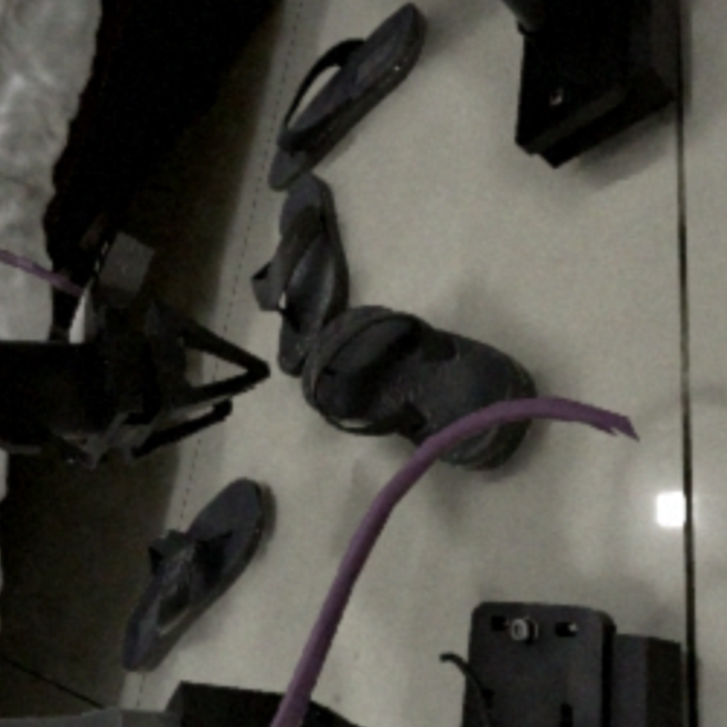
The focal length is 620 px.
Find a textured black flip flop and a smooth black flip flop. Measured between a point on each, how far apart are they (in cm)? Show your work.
Textured black flip flop: pixel (394, 356), depth ≈ 46.7 cm
Smooth black flip flop: pixel (379, 56), depth ≈ 64.5 cm
Gap in the image plane ≈ 33.9 cm
Depth gap = 64.5 − 46.7 = 17.8 cm
Distance = √(gap in the image plane² + depth gap²) = √(33.9² + 17.8²) = 38.3 cm
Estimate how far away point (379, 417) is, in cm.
45.2
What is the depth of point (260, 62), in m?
1.065
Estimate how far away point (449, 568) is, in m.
0.380
